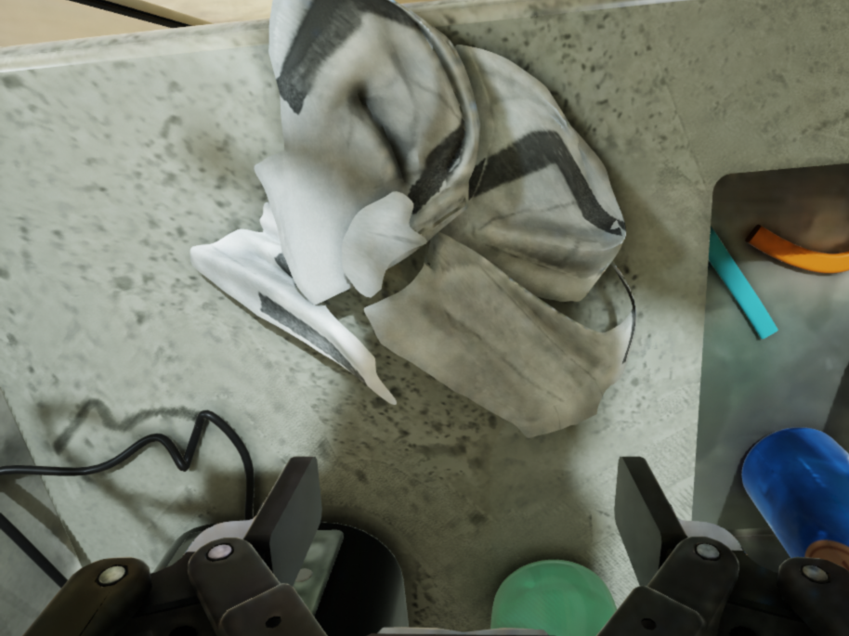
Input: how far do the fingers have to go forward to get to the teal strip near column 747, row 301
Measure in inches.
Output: 11.7 in
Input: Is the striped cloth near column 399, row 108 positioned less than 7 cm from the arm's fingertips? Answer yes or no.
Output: no
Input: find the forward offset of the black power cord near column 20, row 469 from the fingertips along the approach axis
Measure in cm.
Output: 13.3 cm
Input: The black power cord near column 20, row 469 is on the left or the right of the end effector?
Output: left
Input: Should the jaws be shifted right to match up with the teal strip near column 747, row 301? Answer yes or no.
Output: yes
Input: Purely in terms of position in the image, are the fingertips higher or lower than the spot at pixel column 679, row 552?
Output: higher
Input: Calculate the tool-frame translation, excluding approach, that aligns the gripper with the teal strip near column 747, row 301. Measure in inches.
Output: 9.1 in right, then 0.9 in down
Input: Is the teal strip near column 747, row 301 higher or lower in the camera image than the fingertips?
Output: higher
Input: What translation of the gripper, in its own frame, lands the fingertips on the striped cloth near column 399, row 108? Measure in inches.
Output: 1.2 in left, then 4.4 in up, then 4.2 in forward
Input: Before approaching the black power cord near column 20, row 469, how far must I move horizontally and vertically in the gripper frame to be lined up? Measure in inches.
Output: 10.4 in left, then 3.3 in down
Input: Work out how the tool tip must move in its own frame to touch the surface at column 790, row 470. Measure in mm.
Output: 269 mm right, then 160 mm down, then 257 mm forward
